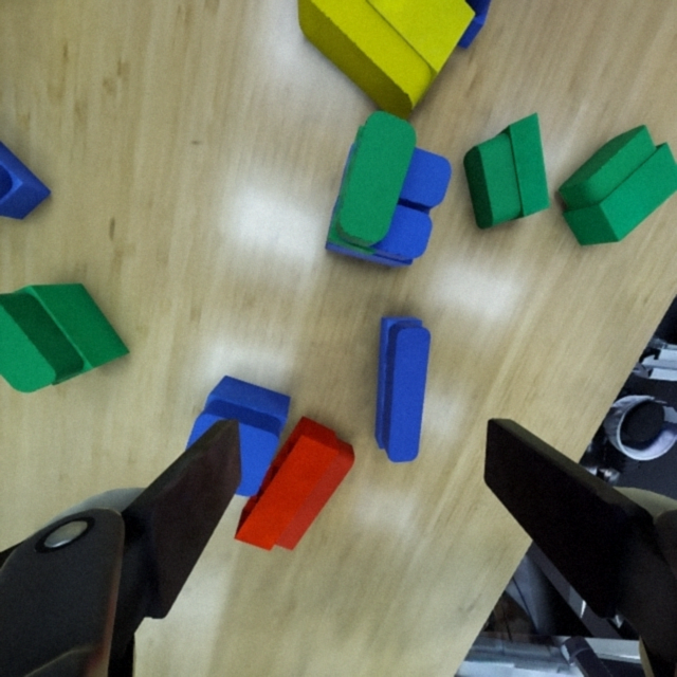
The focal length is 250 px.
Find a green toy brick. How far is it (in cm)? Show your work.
Position in the image: (49, 350)
Opposite edges: (41, 284), (69, 378)
Apparent span = √((69 − 41)² + (378 − 284)²) = 98 px
Actual span ≈ 6.5 cm
Distance = focal length × actual span / apparent span = 250 × 6.5 / 98 = 16.6 cm
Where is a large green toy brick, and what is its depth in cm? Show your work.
Position in the image: (639, 172)
Opposite edges: (590, 156), (645, 217)
Apparent span = √((645 − 590)² + (217 − 156)²) = 82 px
Actual span ≈ 6.6 cm
Distance = focal length × actual span / apparent span = 250 × 6.6 / 82 = 20.1 cm
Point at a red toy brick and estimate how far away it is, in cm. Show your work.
Position in the image: (272, 518)
Opposite edges: (259, 546), (334, 430)
Apparent span = √((334 − 259)² + (546 − 430)²) = 138 px
Actual span ≈ 13.1 cm
Distance = focal length × actual span / apparent span = 250 × 13.1 / 138 = 23.7 cm
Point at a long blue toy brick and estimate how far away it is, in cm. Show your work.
Position in the image: (397, 389)
Opposite edges: (398, 462), (406, 317)
Apparent span = √((406 − 398)² + (462 − 317)²) = 145 px
Actual span ≈ 12.8 cm
Distance = focal length × actual span / apparent span = 250 × 12.8 / 145 = 22.1 cm
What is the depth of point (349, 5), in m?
0.148
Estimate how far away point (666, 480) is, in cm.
44.6
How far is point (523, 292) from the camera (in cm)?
23.8
